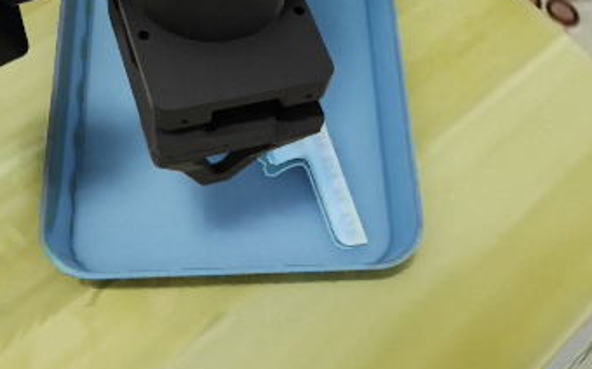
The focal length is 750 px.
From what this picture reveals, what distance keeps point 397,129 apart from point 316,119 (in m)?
0.132

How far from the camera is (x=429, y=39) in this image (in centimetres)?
47.0

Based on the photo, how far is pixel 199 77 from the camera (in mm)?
255

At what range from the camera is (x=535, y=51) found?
1.553ft

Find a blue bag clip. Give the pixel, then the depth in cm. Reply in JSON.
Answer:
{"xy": [307, 154], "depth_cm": 41.4}

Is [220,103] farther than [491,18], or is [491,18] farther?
[491,18]

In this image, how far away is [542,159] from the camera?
0.441 metres

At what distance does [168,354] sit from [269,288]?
6.0cm

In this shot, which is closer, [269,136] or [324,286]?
[269,136]

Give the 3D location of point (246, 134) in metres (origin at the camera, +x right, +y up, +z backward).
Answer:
(-0.018, 0.018, -0.275)

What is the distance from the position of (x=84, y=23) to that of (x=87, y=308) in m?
0.166

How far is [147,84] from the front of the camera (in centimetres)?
25.1

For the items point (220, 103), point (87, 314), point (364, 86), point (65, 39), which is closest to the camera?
point (220, 103)

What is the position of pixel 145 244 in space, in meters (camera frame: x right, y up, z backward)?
(-0.078, -0.031, -0.397)

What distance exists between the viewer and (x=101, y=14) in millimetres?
453

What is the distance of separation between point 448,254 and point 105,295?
182 mm

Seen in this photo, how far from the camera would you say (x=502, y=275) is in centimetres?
40.8

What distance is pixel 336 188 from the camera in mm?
411
